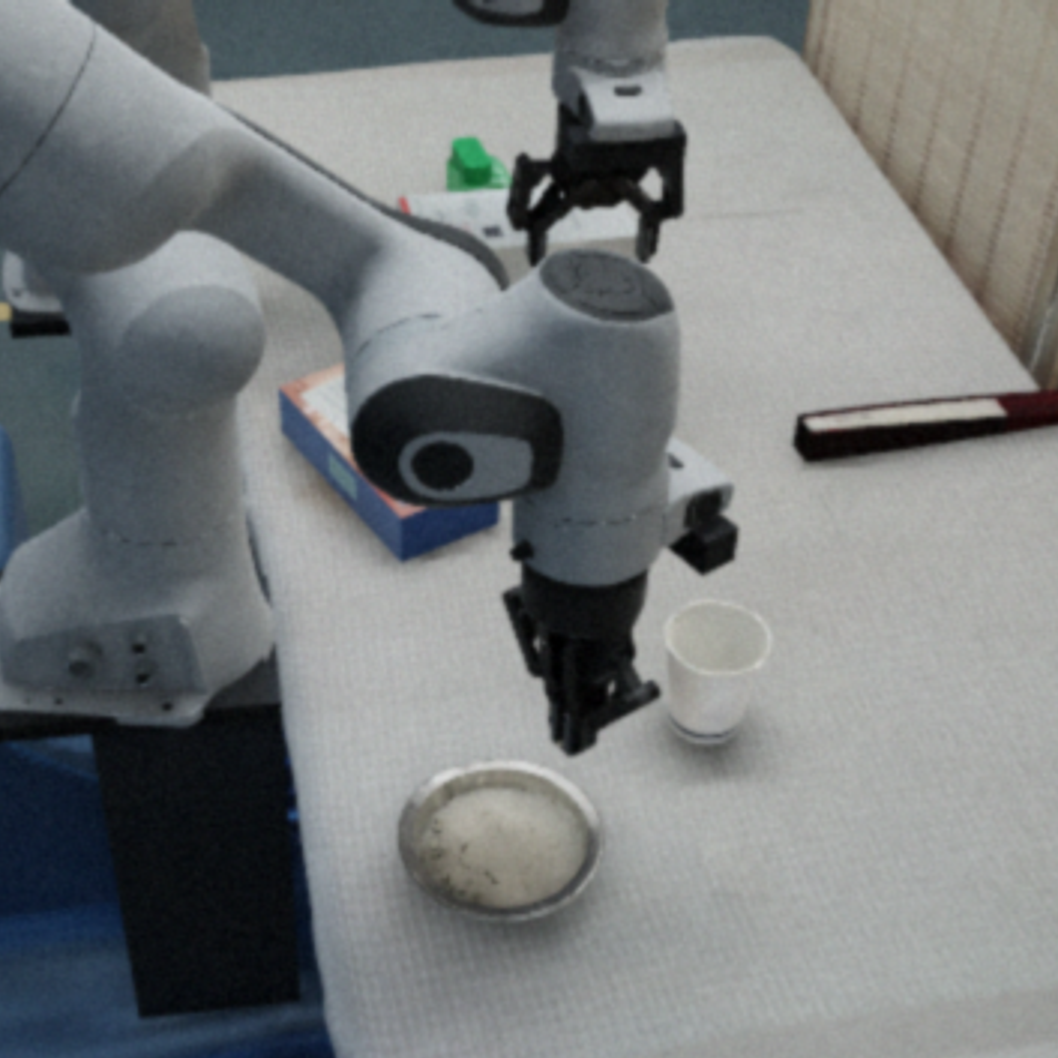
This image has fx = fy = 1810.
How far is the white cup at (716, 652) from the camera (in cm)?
130.2
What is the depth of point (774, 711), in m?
1.340
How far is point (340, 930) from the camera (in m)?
1.185
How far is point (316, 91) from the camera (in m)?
2.013
